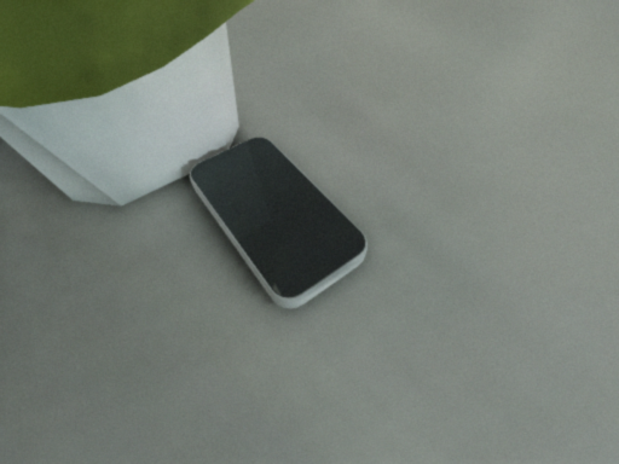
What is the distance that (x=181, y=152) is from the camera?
213 mm

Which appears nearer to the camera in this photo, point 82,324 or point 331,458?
point 331,458

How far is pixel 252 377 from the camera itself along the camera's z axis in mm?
153

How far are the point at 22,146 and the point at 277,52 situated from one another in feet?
0.780

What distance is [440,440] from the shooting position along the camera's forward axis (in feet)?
0.453

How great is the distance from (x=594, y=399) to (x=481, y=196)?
0.122m

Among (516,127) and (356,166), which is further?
(516,127)

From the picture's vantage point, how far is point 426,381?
0.497 ft

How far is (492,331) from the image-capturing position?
16.4 centimetres

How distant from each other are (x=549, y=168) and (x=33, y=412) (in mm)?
332

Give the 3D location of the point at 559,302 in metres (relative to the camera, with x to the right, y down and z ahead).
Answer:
(0.134, 0.038, 0.172)

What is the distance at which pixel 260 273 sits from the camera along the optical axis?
0.169 meters

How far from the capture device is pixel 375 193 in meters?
0.216

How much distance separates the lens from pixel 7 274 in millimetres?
186

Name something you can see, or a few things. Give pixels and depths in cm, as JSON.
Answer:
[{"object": "small black slab", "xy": [324, 249], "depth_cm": 17.6}]

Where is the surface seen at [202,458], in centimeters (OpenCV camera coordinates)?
(-4.5, 9.6, 13.6)

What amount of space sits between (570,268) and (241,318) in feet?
0.613

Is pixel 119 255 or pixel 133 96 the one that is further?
pixel 119 255
